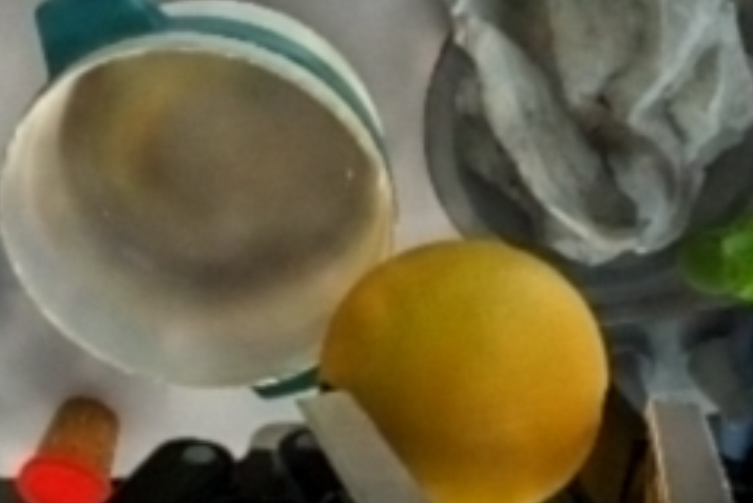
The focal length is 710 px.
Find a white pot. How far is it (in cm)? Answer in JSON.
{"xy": [166, 134], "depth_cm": 25.1}
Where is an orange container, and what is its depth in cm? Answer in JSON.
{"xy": [93, 425], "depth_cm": 35.1}
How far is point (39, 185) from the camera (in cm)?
23.0
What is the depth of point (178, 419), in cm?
37.3
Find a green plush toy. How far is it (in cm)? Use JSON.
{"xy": [716, 254], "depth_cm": 26.4}
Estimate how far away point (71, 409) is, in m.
0.36
